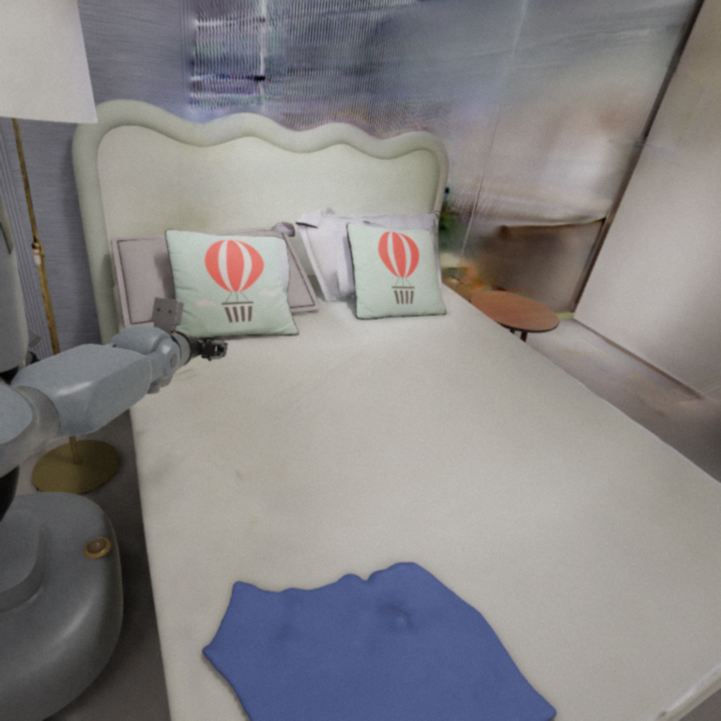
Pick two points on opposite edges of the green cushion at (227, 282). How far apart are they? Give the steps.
Actual size: about 41.2 cm
Endpoints: (172, 283), (289, 281)
Apparent size = sqrt((289 - 172)^2 + (283 - 281)^2) = 117 px
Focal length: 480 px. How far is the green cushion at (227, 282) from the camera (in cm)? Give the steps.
Depth = focal length * actual size / apparent size = 480 * 41.2 / 117 = 169.0 cm
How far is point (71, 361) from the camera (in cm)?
58.4
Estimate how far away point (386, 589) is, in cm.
93.2
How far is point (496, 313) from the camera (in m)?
2.511
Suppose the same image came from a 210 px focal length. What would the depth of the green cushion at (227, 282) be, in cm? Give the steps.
Depth = focal length * actual size / apparent size = 210 * 41.2 / 117 = 73.9 cm
